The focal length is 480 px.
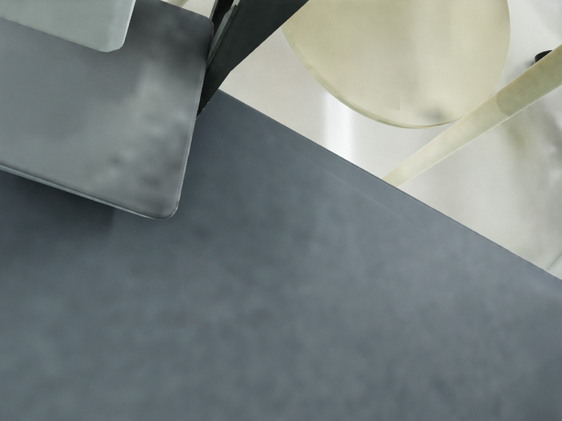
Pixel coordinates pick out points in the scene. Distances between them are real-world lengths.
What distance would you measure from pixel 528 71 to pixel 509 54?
0.71 metres

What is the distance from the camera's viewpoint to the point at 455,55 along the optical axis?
73.1 cm

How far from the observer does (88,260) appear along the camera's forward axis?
0.655ft

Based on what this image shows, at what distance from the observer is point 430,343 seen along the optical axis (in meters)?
0.26

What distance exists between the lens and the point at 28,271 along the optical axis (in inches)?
7.47

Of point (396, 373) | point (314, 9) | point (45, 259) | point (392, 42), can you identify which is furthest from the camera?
point (392, 42)

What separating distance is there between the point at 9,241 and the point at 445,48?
68.9 centimetres

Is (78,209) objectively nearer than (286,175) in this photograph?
Yes

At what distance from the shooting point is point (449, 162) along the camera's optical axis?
105.4cm

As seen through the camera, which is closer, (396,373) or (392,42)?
(396,373)

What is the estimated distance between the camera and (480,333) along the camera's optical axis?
278mm

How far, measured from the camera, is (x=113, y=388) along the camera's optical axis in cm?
19.6

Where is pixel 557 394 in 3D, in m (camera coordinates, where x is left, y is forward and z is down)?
(-0.162, 0.293, 0.109)

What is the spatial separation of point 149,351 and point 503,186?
1.06 m

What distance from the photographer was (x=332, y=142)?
0.95 metres

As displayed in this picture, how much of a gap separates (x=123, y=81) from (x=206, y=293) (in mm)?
102

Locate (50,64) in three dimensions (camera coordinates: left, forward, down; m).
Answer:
(0.073, 0.149, -0.047)

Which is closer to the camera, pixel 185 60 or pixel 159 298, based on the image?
pixel 185 60

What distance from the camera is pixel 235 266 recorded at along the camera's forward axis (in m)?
0.23

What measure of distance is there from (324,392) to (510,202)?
1.00m

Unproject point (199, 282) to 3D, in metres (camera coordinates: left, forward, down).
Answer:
(0.037, 0.217, 0.033)

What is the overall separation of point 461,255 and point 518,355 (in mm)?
68

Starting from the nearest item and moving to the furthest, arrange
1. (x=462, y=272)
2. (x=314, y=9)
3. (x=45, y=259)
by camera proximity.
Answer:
(x=45, y=259)
(x=462, y=272)
(x=314, y=9)
